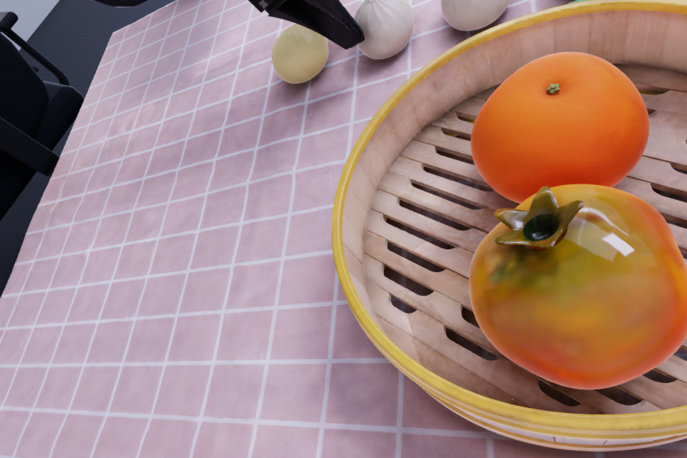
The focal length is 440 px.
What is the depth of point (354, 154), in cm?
25.5
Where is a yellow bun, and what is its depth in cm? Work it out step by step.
Location: (293, 61)
Opposite edges: (274, 43), (323, 68)
Span in the image = sqrt((323 - 274)^2 + (68 - 43)^2) = 55 px
Real span: about 4.8 cm
Depth = focal length * real span / span in the image = 440 * 4.8 / 55 = 38.4 cm
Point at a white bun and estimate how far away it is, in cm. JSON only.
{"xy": [384, 11], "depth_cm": 34.7}
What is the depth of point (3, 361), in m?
0.435
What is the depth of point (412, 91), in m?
0.266
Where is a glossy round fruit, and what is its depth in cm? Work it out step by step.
Location: (620, 294)
Opposite edges: (537, 192), (621, 383)
Span in the image = sqrt((621 - 537)^2 + (383 - 192)^2) = 209 px
Real span: about 7.1 cm
Depth = focal length * real span / span in the image = 440 * 7.1 / 209 = 14.9 cm
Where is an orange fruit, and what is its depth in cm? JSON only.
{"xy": [562, 136], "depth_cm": 18.6}
